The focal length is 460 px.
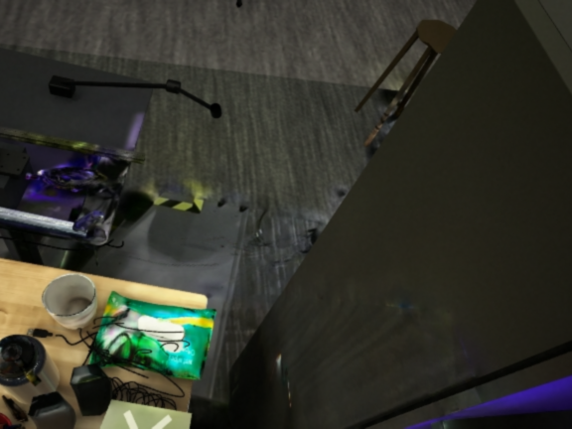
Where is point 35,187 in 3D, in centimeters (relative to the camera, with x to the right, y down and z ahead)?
(-71.8, -7.8, 128.1)

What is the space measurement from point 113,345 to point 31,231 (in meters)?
0.48

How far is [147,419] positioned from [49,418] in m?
0.16

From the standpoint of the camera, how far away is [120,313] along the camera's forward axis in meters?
1.00

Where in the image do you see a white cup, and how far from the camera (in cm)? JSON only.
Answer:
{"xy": [76, 309], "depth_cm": 101.1}

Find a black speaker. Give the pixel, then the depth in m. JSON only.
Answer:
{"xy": [93, 397], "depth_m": 0.851}

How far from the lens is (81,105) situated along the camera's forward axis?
58.76 inches

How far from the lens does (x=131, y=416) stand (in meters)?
0.80

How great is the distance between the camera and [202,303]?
3.613 feet

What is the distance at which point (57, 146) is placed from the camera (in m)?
1.36

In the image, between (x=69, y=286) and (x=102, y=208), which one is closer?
(x=69, y=286)

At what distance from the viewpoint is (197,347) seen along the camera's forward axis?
101.1cm

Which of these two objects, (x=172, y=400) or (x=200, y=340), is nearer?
(x=172, y=400)

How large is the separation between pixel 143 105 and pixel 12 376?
104.0 centimetres

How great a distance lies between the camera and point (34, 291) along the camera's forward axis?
3.320 feet

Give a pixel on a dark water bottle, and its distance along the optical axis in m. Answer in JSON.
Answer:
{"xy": [42, 374], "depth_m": 0.797}

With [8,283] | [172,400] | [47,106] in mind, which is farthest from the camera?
[47,106]

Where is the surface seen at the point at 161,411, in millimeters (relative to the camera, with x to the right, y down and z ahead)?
(-225, 352, 812)

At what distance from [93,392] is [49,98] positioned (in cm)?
104.0

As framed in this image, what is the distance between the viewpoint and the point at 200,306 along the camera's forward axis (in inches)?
43.15
